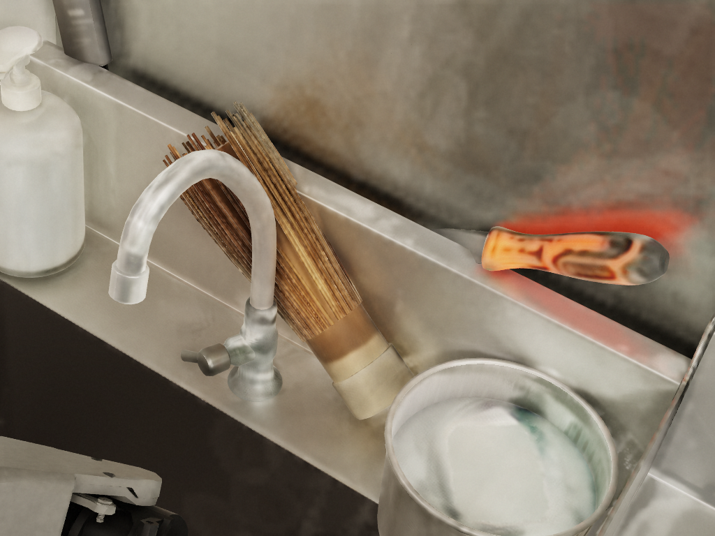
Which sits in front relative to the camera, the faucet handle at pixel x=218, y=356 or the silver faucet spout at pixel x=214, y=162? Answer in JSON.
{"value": "silver faucet spout"}
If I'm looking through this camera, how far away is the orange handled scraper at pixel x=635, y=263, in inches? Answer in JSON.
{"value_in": 28.8}
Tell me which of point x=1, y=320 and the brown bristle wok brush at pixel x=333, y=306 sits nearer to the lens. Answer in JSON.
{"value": "brown bristle wok brush at pixel x=333, y=306"}
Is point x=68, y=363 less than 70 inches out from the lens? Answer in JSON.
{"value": true}
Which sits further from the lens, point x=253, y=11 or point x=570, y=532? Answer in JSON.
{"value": "point x=253, y=11"}
